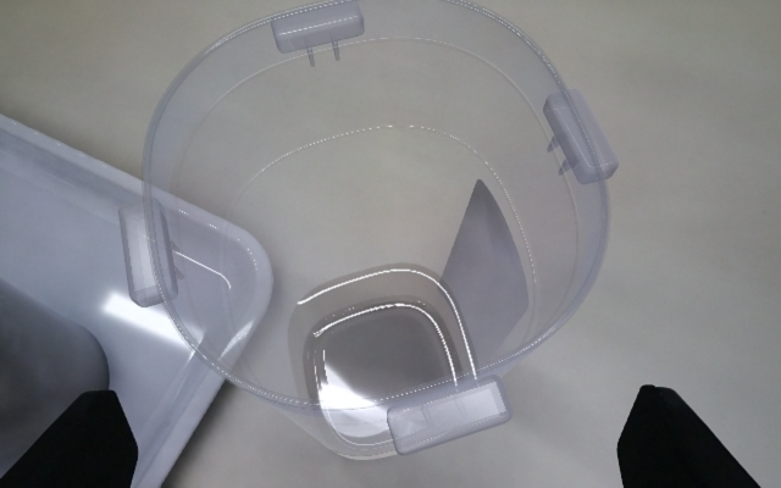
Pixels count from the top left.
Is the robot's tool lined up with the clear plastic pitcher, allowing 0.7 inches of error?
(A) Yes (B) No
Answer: (A) Yes
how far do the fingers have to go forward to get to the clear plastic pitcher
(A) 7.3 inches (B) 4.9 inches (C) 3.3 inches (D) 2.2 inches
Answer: (C) 3.3 inches
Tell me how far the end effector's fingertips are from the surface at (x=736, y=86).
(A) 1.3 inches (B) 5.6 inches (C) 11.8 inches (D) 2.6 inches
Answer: (C) 11.8 inches
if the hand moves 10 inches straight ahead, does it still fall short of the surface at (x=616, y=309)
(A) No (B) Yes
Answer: (A) No
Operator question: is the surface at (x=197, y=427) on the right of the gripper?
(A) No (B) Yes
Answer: (A) No
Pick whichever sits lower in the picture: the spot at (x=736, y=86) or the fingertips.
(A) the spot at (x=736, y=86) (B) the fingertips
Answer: (B) the fingertips
